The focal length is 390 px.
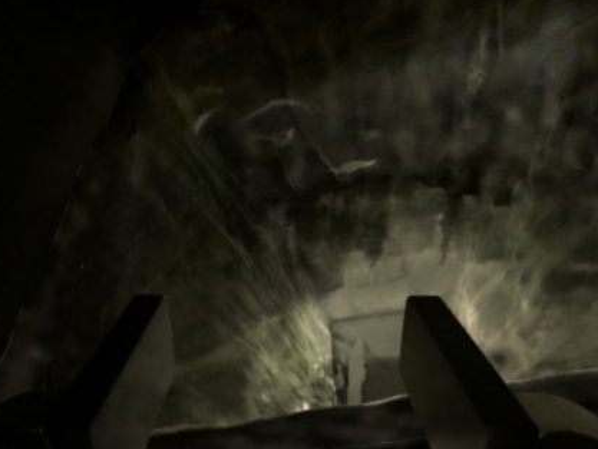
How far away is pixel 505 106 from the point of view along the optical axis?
363mm

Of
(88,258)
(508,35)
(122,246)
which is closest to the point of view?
(88,258)

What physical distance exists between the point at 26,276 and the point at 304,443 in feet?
0.593

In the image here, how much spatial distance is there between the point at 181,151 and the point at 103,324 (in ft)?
0.608

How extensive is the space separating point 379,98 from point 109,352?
0.388 metres

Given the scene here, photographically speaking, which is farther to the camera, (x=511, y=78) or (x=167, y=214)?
(x=511, y=78)

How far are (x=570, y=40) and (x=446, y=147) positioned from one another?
0.164 meters

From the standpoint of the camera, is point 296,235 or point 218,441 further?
point 296,235

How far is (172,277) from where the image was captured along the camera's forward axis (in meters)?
0.294

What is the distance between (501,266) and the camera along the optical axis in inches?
19.87

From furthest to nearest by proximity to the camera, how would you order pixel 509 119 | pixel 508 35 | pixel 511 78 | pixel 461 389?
pixel 509 119 → pixel 511 78 → pixel 508 35 → pixel 461 389

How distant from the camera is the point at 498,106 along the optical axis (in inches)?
14.49

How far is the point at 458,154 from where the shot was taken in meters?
0.427

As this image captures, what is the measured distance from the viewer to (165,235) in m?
0.294

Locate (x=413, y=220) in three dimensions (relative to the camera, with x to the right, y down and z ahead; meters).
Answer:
(0.170, -0.007, 0.588)

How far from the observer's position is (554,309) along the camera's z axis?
15.03 inches

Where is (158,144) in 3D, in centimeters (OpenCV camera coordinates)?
(-11.9, -6.8, 31.9)

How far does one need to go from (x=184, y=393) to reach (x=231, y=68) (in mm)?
306

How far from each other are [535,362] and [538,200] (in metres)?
0.187

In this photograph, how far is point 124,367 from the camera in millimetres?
62

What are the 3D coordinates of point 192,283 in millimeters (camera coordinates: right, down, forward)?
(-89, 49, 320)

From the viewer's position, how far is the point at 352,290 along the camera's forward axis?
72.1 cm
